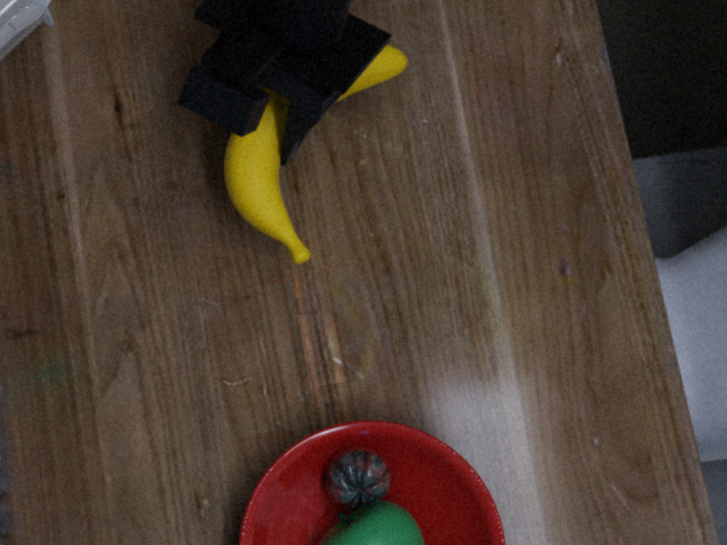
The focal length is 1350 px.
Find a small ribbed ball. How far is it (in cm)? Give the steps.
Pixel: (368, 485)
Opposite edges: (326, 489), (387, 464)
Apparent size = sqrt((387 - 326)^2 + (489 - 464)^2) = 66 px
True size ≈ 4.1 cm
Depth = focal length * true size / apparent size = 1350 * 4.1 / 66 = 83.9 cm
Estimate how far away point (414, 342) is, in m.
0.919
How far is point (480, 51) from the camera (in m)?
0.966
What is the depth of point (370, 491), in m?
0.844
